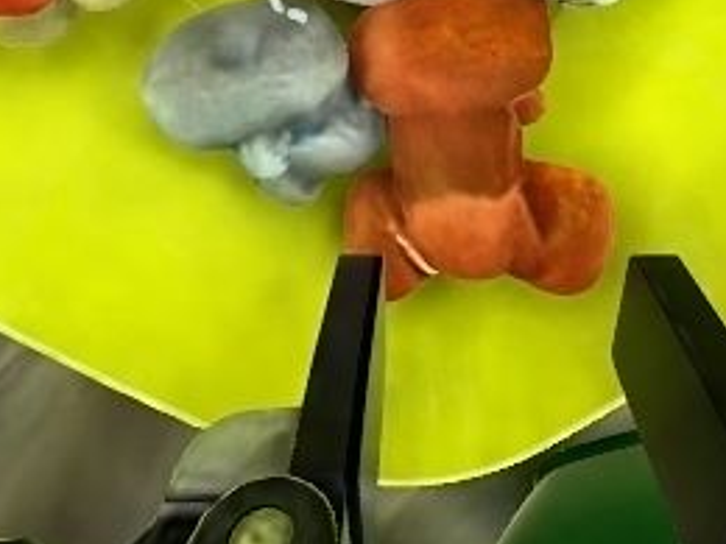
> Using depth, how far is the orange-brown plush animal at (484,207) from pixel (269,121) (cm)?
About 5.1 cm
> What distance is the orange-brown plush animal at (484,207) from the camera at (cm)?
About 12.8 cm
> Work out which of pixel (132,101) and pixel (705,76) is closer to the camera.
Pixel (705,76)
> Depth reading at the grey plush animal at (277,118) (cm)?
About 12.5 cm
